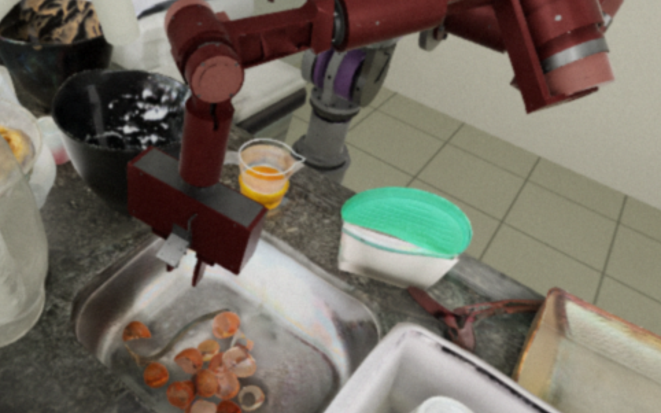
> Answer this for the image: the clear measuring cup at (257,157) closer to the camera than the small bin at (423,246)? True or false?
False
> Depth to the spot at pixel (261,61), please. Use a full sentence.
The distance between the lens and the spot at pixel (261,61) is 452 mm.
> what is distance of the spot at pixel (324,158) to the camera
Use a full sentence.
Looking through the camera, the spot at pixel (324,158) is about 1200 mm away.
> depth of the spot at pixel (357,196)
Use a full sentence.
From the viewpoint of this photo, the spot at pixel (357,196) is 627 mm away.
